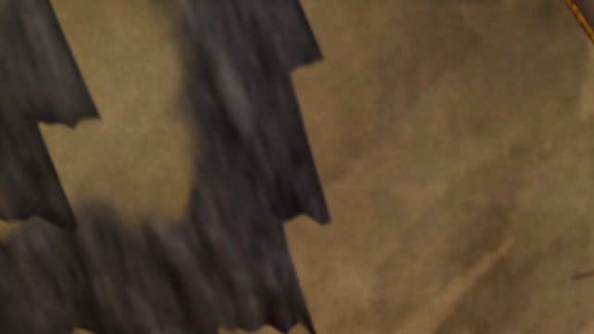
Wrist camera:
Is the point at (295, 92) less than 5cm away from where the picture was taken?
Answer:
no
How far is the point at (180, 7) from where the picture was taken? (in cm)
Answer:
11.4
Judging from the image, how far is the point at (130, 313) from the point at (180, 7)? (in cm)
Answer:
7.3
